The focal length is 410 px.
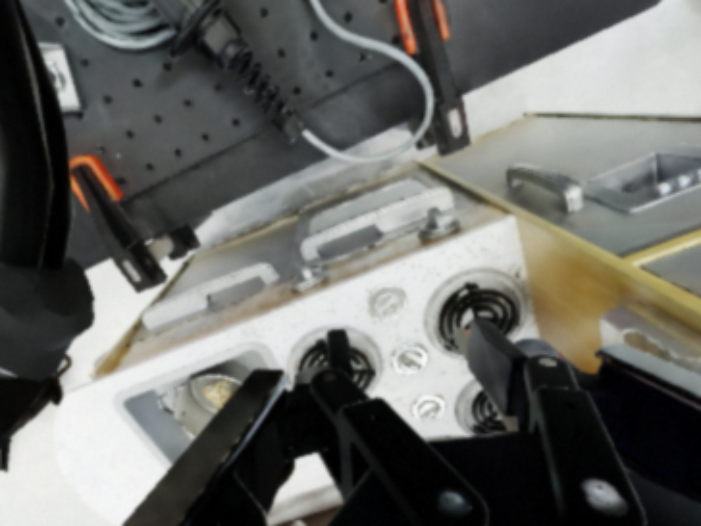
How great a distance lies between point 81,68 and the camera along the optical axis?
0.294 m

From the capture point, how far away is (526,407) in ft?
0.405

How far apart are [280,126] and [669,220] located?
35.0cm

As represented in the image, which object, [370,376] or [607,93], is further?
[607,93]

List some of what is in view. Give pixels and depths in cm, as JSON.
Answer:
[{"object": "grey flat panel", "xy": [642, 166], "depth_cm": 53.8}, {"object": "oven door", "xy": [355, 226], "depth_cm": 63.9}]

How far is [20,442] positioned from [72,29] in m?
1.515

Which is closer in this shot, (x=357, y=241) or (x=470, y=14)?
(x=470, y=14)

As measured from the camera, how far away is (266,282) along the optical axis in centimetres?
65.5

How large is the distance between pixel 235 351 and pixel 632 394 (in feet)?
1.643

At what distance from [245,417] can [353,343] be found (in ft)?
1.530

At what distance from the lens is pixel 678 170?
0.507 meters

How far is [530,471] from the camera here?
0.266 ft

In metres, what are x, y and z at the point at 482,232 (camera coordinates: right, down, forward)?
(0.156, -0.030, 0.521)

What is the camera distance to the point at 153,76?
11.79 inches

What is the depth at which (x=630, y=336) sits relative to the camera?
354 mm

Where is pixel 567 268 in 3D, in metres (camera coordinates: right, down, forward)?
(0.213, 0.012, 0.428)

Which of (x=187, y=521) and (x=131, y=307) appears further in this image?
(x=131, y=307)

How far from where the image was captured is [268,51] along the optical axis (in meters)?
0.302
